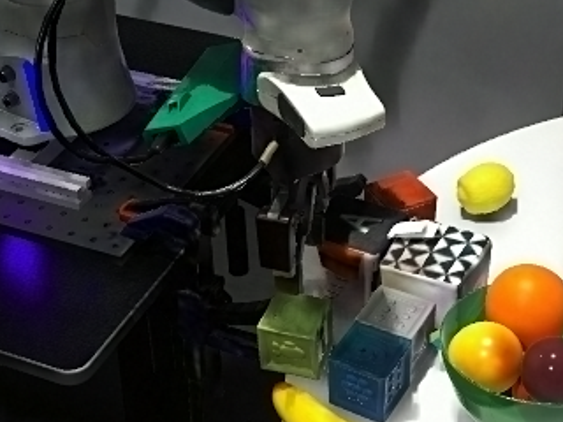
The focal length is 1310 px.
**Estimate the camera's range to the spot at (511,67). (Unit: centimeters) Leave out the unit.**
224

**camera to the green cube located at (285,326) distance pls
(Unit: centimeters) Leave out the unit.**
115

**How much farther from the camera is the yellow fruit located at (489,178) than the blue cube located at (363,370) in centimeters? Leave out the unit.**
23

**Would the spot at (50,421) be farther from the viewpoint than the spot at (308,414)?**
Yes

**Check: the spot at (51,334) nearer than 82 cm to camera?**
No

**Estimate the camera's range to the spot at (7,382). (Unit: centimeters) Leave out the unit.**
223

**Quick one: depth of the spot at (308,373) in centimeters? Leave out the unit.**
116

